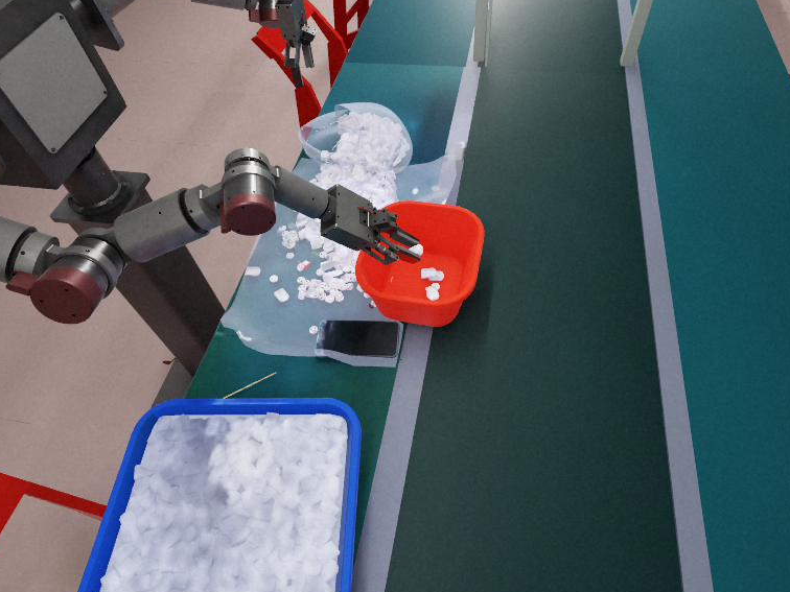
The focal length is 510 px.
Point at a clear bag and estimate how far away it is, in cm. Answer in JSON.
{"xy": [391, 133], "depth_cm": 126.0}
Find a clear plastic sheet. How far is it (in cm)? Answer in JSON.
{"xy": [269, 315], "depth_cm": 107.2}
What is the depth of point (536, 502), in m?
0.829
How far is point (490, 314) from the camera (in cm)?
105.1
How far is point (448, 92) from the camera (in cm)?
152.4
